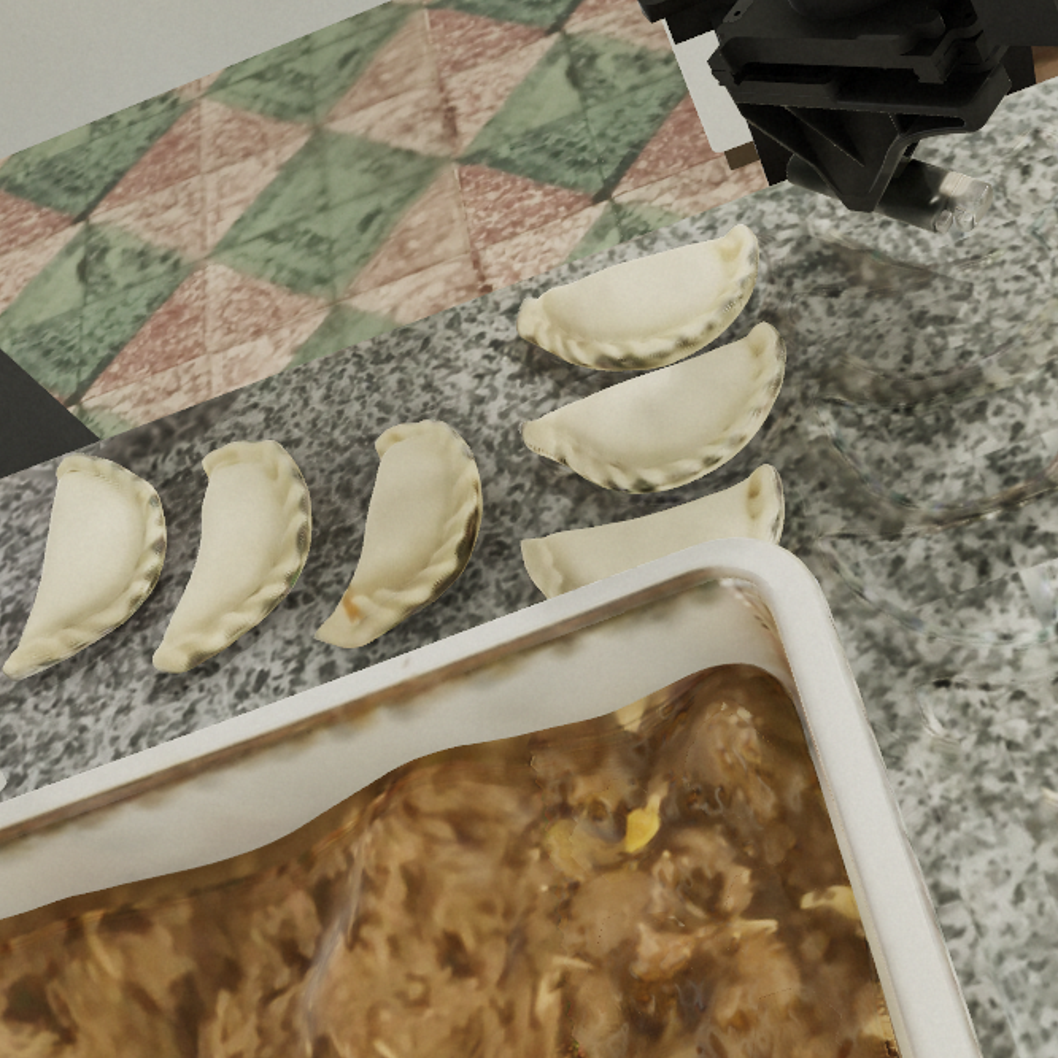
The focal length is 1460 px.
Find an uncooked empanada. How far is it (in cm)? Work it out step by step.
Location: (628, 429)
Opposite edges: (569, 468), (782, 378)
Apparent size = sqrt((782 - 569)^2 + (468 - 378)^2) = 231 px
Actual size ≈ 8.7 cm
Distance = focal length * actual size / apparent size = 1460 * 8.7 / 231 = 55.0 cm
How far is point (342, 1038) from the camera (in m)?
0.415
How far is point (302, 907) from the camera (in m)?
0.447
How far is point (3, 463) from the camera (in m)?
0.847
